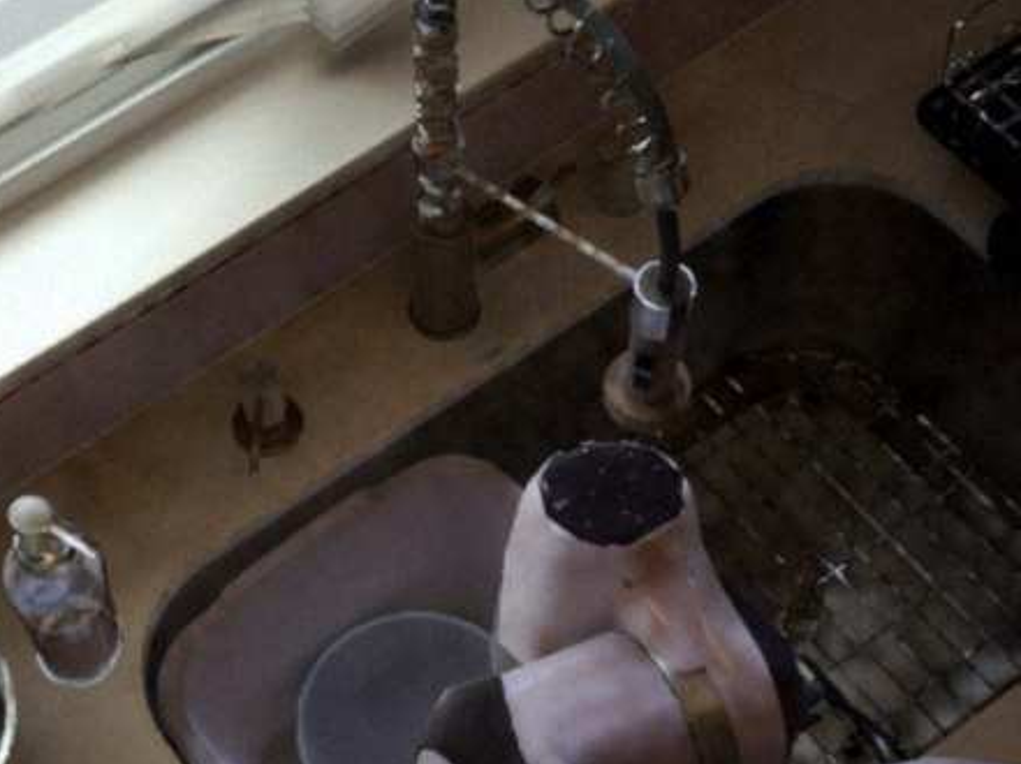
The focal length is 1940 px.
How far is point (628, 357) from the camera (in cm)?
116.1
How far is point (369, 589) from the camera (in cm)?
147.1
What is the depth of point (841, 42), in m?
1.54
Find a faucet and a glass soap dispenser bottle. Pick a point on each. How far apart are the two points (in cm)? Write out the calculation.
Faucet: at (633, 394), depth ≈ 118.0 cm
Glass soap dispenser bottle: at (68, 637), depth ≈ 125.2 cm
Gap across the image ≈ 38.4 cm
Depth gap = 125.2 - 118.0 = 7.2 cm
Total distance = sqrt(gap across the image^2 + depth gap^2) = sqrt(38.4^2 + 7.2^2) = 39.1 cm
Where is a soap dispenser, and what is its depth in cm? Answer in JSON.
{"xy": [260, 387], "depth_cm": 134.5}
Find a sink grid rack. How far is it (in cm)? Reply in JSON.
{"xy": [811, 394], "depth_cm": 165.3}
